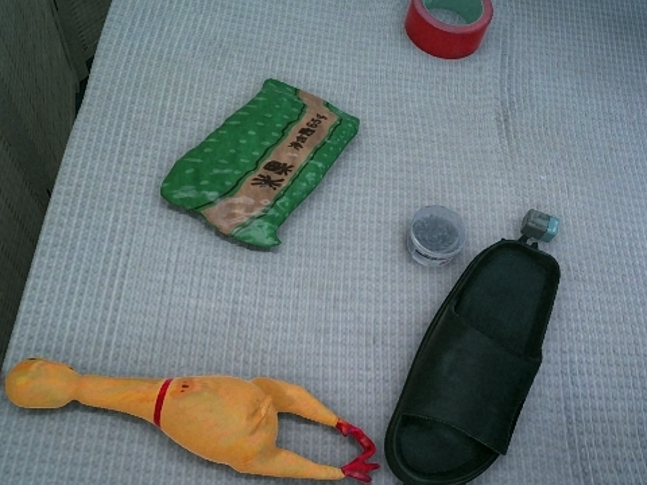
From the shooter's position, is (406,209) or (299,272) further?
(406,209)

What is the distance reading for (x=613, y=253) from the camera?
2.294 ft

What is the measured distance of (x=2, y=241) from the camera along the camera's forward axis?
0.990 meters

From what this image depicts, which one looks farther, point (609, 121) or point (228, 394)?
point (609, 121)

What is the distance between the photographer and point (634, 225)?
72.1cm

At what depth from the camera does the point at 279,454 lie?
1.743 feet

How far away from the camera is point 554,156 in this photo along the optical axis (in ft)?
2.477

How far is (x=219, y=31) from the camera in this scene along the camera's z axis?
2.583 ft

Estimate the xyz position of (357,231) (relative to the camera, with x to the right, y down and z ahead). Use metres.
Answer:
(0.037, -0.012, 0.677)

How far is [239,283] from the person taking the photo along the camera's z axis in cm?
63.5

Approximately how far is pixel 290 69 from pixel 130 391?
428 mm

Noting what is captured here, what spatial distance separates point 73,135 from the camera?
694 mm

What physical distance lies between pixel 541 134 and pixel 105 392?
1.868 feet

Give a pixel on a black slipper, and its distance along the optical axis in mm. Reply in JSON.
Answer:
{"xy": [430, 445], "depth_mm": 564}

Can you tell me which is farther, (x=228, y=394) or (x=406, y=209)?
(x=406, y=209)

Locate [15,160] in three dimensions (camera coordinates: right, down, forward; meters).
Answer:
(-0.489, -0.130, 1.030)

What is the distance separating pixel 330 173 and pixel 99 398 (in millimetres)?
333

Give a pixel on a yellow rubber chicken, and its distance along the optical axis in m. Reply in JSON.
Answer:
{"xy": [223, 407], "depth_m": 0.511}

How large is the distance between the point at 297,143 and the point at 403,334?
0.772 ft

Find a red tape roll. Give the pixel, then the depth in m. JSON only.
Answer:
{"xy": [469, 34], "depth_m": 0.775}
